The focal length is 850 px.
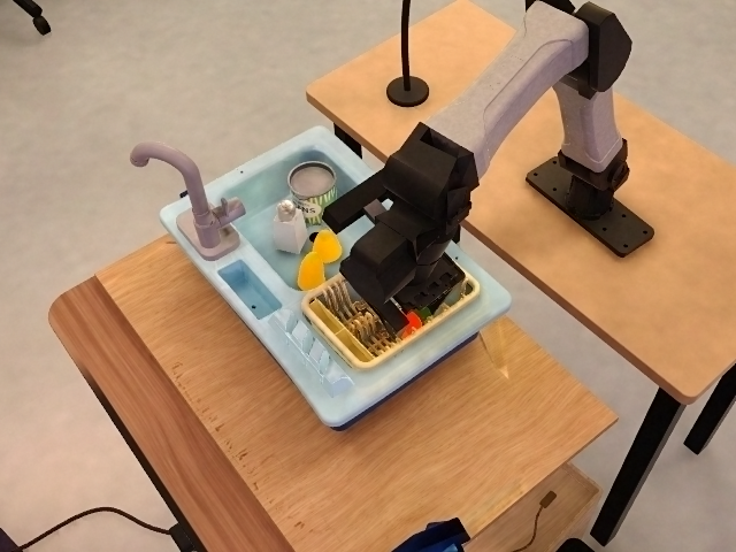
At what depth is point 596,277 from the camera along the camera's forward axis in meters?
1.179

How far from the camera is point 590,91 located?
0.920 metres

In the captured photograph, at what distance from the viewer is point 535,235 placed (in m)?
1.229

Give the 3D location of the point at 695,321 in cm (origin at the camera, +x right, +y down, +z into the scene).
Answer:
(43.6, 6.0, 113.0)

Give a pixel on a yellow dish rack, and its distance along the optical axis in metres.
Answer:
[330,332], 0.972 metres

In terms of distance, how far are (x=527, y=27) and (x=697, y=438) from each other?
1126mm

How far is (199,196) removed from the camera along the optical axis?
38.70 inches

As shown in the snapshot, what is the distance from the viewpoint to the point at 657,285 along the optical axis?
1167mm

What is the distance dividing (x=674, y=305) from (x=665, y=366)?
0.100 meters

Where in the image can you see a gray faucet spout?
(182, 160)

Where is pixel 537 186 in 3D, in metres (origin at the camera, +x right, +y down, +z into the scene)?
(0.254, -0.133, 1.270)

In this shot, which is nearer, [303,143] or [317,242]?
[317,242]

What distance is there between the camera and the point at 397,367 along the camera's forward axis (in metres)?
0.951

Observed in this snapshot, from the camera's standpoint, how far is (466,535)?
33.67 inches

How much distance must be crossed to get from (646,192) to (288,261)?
555 mm

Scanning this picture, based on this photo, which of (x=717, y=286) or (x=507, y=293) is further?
(x=717, y=286)

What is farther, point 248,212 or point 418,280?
point 248,212

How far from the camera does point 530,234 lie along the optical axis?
1231 millimetres

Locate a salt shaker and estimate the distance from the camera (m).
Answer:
[290, 225], 1.085 m

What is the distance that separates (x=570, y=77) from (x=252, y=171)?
1.435 feet

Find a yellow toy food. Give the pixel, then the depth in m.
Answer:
(327, 237), 1.092 m
